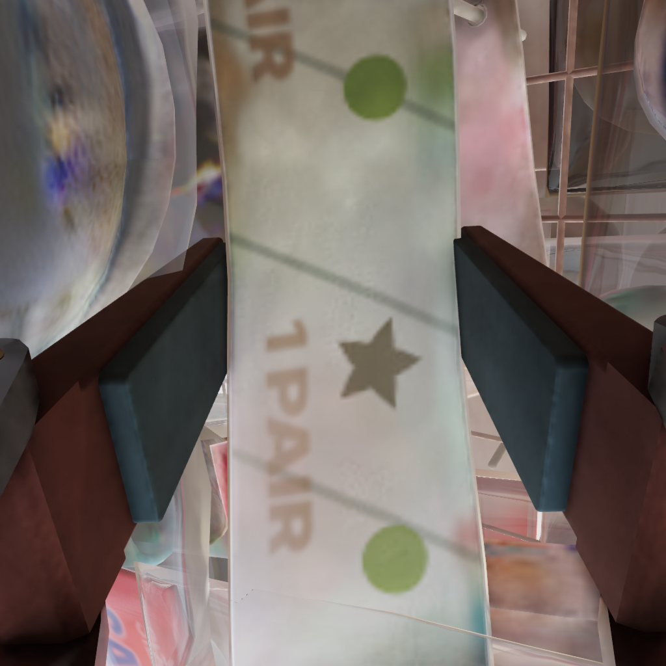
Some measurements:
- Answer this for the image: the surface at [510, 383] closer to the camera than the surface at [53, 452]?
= no
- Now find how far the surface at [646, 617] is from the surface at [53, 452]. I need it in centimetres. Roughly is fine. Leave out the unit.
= 5
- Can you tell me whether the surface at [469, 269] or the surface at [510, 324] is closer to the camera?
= surface at [510, 324]
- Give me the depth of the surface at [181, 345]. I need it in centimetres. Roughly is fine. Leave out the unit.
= 7
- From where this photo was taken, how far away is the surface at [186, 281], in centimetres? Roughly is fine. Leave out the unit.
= 8
